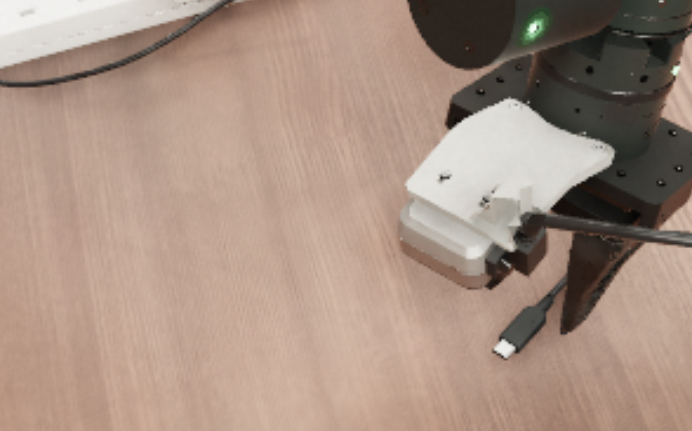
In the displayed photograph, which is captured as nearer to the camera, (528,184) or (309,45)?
(528,184)

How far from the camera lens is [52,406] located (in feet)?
2.380

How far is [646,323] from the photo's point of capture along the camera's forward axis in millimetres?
739

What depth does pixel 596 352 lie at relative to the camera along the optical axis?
0.730 metres

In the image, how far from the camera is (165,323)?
0.751 m

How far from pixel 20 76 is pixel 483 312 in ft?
0.973

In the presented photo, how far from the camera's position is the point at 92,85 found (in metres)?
0.851

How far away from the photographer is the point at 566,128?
0.639 meters

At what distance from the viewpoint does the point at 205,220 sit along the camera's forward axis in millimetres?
790

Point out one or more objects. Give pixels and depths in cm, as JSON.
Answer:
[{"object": "cable plug", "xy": [533, 316], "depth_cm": 73.7}]

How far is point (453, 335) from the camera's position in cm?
74.0

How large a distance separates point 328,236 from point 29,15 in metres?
0.216

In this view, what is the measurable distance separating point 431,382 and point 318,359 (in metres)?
0.054

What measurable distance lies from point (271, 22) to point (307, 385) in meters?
0.240

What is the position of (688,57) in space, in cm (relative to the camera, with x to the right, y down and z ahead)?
(18.2, -8.4, 84.2)

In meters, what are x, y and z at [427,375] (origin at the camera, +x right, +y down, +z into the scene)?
(0.038, 0.074, 0.727)
